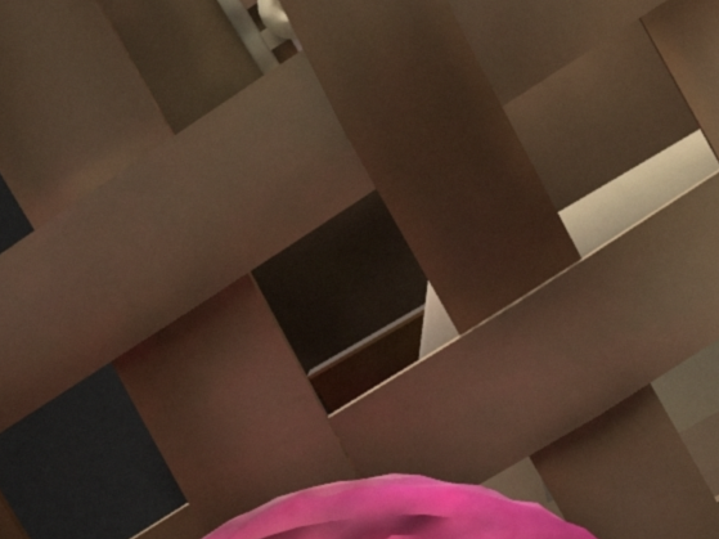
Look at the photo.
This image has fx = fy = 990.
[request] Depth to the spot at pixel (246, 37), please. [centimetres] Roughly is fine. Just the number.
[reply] 82
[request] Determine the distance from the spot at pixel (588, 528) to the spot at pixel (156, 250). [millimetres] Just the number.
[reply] 60
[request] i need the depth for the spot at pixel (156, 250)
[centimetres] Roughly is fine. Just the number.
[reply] 12
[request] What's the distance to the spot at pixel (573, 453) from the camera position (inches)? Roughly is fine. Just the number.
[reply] 5
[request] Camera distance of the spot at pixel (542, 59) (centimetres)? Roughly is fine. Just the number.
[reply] 11
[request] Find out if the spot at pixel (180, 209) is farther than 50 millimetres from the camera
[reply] Yes.
